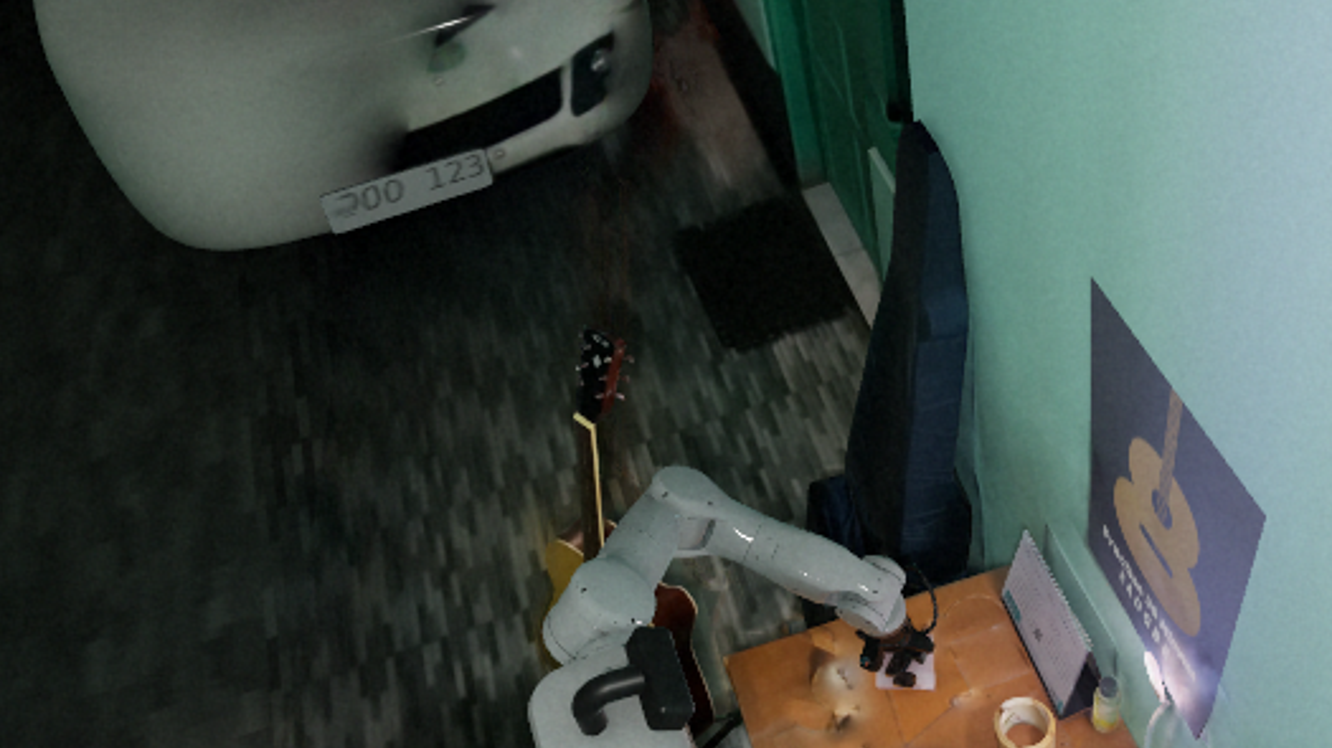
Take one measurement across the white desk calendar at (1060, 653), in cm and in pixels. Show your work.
True size ≈ 26.4 cm
Edge pixels: (1014, 560), (1088, 707)
Size in the image = √((1088 - 1014)² + (707 - 560)²) = 165 px
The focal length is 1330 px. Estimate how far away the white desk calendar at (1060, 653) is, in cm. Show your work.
Distance = focal length · true size / size in the image = 1330 · 26.4 / 165 = 212.8 cm
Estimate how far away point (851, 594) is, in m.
1.951
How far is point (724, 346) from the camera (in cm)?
363.0
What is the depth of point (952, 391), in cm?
228.7
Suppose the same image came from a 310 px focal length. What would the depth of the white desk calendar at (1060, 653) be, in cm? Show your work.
Distance = focal length · true size / size in the image = 310 · 26.4 / 165 = 49.6 cm
